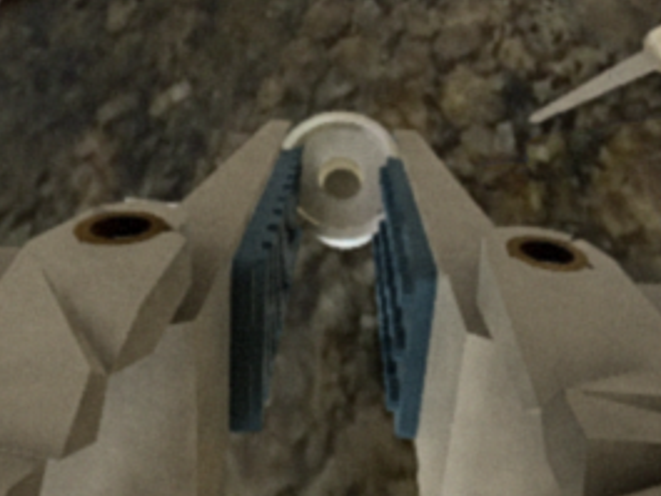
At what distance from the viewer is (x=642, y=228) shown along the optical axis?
0.169 meters

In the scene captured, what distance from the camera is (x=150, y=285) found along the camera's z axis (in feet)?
0.109

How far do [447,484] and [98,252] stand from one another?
1.20 inches

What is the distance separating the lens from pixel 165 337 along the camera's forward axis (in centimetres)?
3.8

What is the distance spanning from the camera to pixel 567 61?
18.0 centimetres

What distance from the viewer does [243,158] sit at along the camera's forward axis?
0.248ft

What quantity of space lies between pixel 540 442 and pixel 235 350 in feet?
0.089

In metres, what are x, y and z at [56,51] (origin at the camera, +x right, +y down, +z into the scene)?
(-0.104, -0.076, 0.209)

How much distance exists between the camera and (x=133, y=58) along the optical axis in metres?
0.204

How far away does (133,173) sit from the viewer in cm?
19.7

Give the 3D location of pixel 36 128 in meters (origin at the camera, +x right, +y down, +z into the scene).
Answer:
(-0.106, -0.045, 0.205)

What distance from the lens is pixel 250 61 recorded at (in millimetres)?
197

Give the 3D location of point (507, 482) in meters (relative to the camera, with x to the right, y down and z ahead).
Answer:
(0.013, 0.017, 0.043)

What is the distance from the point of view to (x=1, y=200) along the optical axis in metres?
0.202
